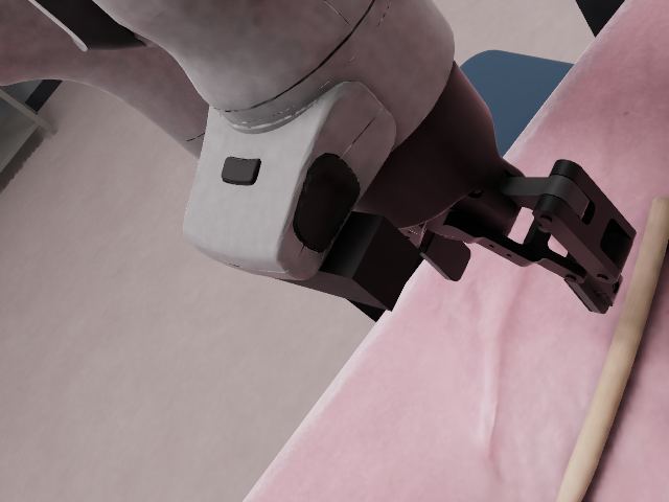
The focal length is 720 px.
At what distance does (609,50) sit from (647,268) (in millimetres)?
229

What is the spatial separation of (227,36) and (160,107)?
0.436 meters

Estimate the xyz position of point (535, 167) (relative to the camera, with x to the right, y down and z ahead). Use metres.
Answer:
(0.165, -0.068, 0.592)

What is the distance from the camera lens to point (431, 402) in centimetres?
53.6

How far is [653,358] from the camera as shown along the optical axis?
452 mm

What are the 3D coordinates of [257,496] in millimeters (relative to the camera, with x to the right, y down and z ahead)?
(-63, 201, 592)

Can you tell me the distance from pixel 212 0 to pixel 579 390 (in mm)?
363

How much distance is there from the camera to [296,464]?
584mm

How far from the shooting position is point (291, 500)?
1.866 ft

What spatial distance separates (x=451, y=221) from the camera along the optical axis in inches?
12.72

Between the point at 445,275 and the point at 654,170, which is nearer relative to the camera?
the point at 445,275

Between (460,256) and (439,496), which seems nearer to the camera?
(460,256)

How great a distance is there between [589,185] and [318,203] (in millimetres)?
118

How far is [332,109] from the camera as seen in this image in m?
0.237

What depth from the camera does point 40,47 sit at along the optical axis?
56.0 centimetres

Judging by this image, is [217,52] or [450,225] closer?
[217,52]

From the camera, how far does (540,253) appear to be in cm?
32.3
